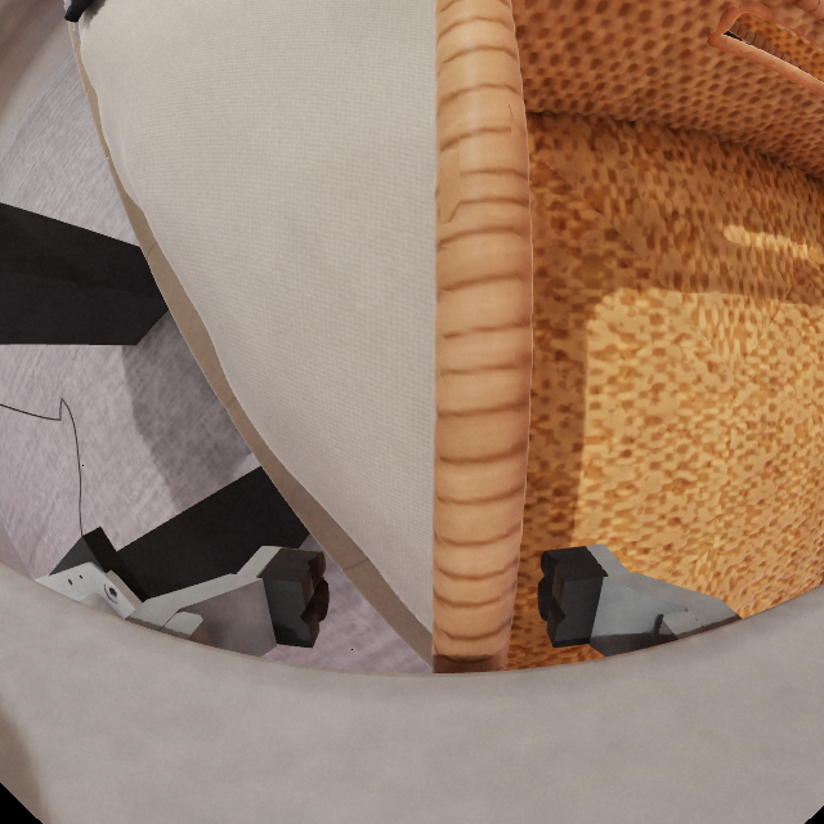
Prompt: How far do I need to slide sideways to line up with the spot at <532, 595>? Answer in a sentence.
Response: Seen from the wrist camera, the spot at <532, 595> is offset from the fingertips by 2.0 inches to the right.

Prompt: How far apart sideways are the gripper tips and the spot at <807, 366>, and in what direction? Answer in a sentence.
Response: The arm's lateral step to align the jaws with the spot at <807, 366> is 8.4 inches to the right.

Prompt: Tell me whether the spot at <209, 358> is above or below the gripper axis in the wrist view, and how far. Answer in a sentence.
Response: Viewed through the wrist-mounted camera, the spot at <209, 358> is displaced vertically from the gripper's boresight by 2.1 inches up.

Prompt: In which direction and by how much should the end effector translate sideways to align with the spot at <209, 358>? Answer in a sentence.
Response: Relative to the jaws, the side-to-side position of the spot at <209, 358> is 9.9 inches to the left.

Prompt: What's the z-distance of the spot at <807, 366> from the camera? Answer in a sentence.
Response: The spot at <807, 366> lies at roughly 5.9 inches from the camera.

Prompt: Forward gap along the approach axis between gripper tips and the spot at <209, 358>? Answer in a sentence.
Response: The approach depth from the fingertips to the spot at <209, 358> is about 12.4 inches.

